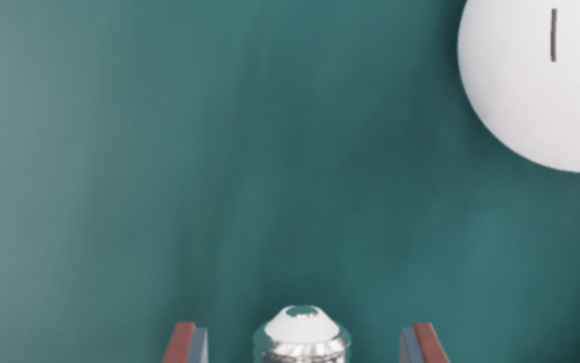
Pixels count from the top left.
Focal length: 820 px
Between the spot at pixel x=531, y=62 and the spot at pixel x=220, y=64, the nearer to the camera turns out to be the spot at pixel x=531, y=62.
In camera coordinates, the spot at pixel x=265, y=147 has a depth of 0.226 metres.
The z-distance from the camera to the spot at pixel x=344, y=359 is 0.200 metres.
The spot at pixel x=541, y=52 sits 0.185 metres from the camera.
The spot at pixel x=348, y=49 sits 0.228 metres from the camera.
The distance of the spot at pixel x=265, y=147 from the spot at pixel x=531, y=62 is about 0.075 metres.
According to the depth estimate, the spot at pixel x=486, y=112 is 0.206 metres from the camera.
